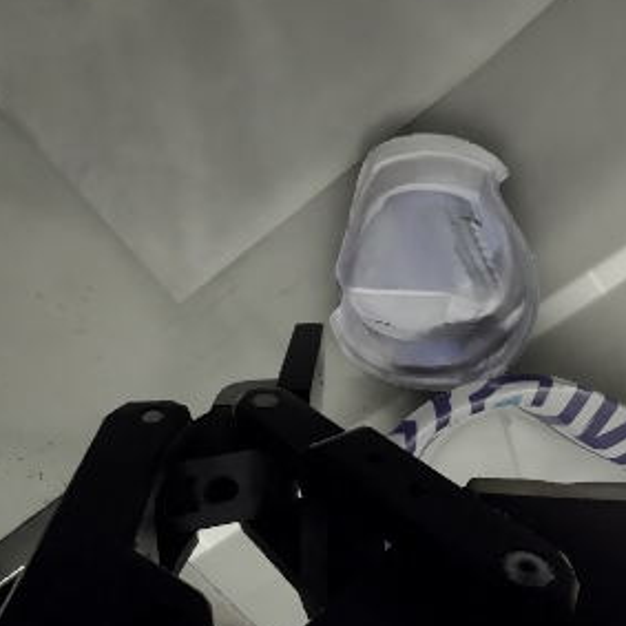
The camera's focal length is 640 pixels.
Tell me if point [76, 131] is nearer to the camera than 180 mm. No.
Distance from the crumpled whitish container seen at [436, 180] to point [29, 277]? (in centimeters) Somewhere around 16.2 cm.
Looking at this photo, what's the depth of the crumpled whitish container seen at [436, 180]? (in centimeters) Roughly 21.5 cm.
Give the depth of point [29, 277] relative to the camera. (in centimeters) It's roughly 26.2 cm from the lens.
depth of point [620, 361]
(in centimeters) Its depth is about 23.1 cm.
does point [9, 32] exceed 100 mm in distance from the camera Yes.
